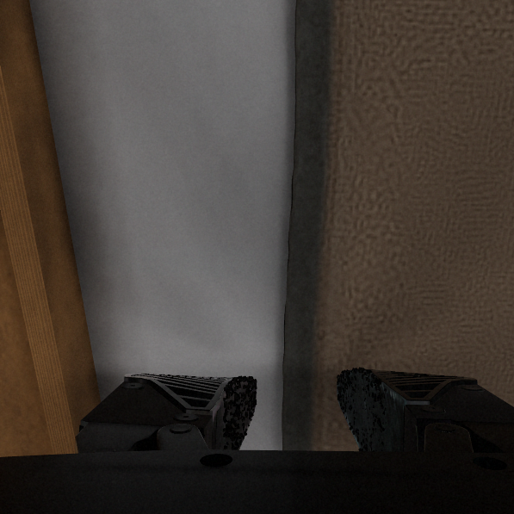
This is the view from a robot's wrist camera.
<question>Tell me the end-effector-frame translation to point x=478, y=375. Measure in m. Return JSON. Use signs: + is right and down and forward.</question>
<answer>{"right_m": 0.064, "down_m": -0.001, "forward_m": 0.007}</answer>
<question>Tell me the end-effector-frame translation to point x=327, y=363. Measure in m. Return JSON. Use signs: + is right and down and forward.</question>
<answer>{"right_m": 0.011, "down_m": -0.006, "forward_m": 0.006}</answer>
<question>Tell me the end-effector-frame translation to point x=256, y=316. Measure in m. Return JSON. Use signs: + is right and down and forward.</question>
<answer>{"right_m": -0.014, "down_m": -0.022, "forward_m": 0.005}</answer>
